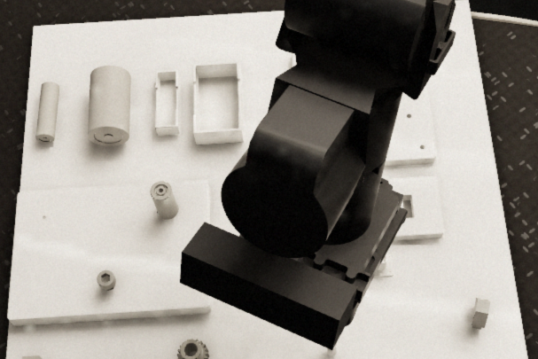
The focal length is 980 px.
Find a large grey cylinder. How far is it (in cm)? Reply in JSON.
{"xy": [115, 95], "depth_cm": 78.9}
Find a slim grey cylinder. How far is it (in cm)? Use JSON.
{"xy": [43, 128], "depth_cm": 79.5}
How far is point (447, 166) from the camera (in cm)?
78.8
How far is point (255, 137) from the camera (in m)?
0.450
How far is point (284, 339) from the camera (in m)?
0.726
